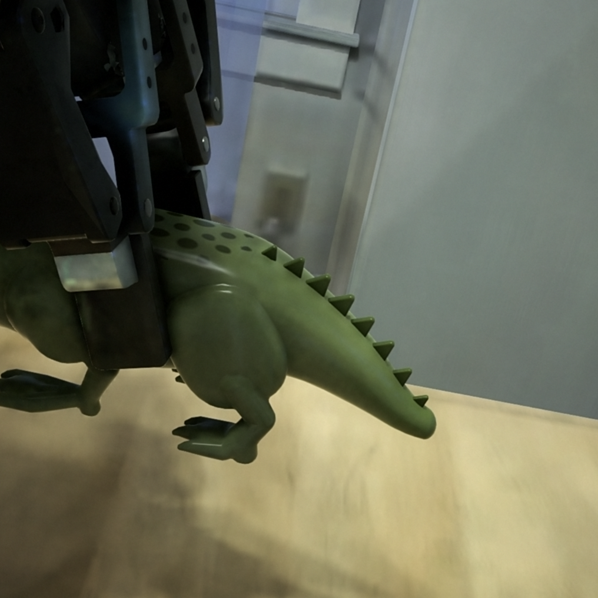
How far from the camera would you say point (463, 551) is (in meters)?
0.375

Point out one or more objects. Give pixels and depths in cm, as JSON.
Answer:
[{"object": "green reptile toy", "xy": [222, 309], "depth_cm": 26.8}]

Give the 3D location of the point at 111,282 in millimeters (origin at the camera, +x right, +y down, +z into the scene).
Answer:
(-45, -4, 250)

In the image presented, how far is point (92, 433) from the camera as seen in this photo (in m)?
0.394

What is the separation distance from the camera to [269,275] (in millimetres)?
275

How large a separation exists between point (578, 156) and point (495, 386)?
32.7 cm

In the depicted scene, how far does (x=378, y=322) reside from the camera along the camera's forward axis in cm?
132.5

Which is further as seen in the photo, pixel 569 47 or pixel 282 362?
pixel 569 47

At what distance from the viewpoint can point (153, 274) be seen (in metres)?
0.264

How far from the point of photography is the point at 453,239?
1262 millimetres

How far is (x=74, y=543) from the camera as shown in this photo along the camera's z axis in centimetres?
34.1

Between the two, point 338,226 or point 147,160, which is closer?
point 147,160

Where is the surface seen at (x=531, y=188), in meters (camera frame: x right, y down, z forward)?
(0.276, -0.131, 1.222)

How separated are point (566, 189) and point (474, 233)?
12.0 centimetres

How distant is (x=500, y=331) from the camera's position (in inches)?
51.79

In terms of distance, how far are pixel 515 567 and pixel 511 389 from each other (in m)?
1.004

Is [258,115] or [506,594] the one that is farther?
[258,115]

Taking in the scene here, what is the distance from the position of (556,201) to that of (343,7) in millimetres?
833
